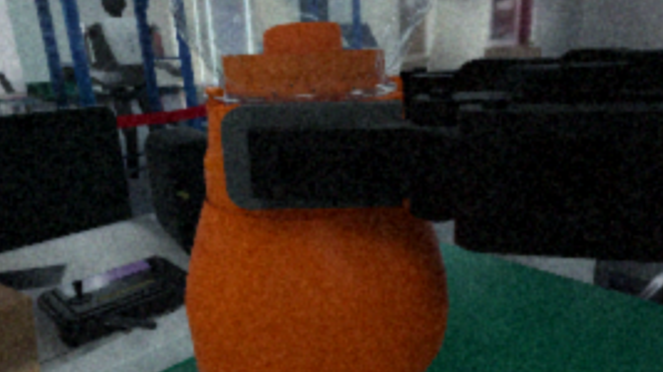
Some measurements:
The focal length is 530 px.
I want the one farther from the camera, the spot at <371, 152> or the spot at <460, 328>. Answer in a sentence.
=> Of the spot at <371, 152> and the spot at <460, 328>, the one with the larger depth is the spot at <460, 328>.
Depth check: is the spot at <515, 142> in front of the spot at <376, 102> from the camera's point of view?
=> yes
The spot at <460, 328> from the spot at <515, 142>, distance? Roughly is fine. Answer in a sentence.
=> distance from the spot at <460, 328> to the spot at <515, 142> is roughly 0.64 m
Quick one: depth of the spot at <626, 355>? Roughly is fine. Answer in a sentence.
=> From the lens, the spot at <626, 355> is about 0.60 m away.
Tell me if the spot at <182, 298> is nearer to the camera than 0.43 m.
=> no
